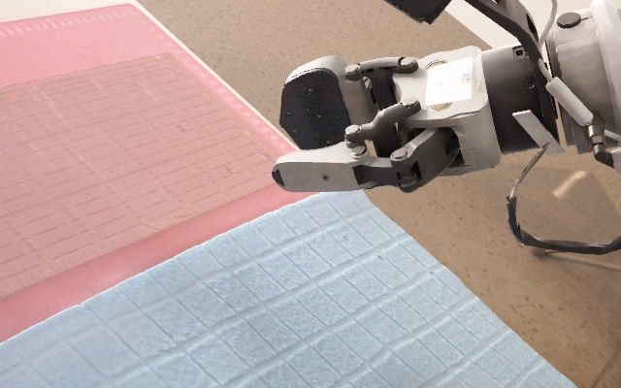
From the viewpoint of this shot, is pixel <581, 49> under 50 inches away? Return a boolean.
true
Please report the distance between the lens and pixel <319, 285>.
34.9 inches
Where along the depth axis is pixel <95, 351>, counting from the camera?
27.9 inches
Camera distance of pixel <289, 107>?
28.6 inches
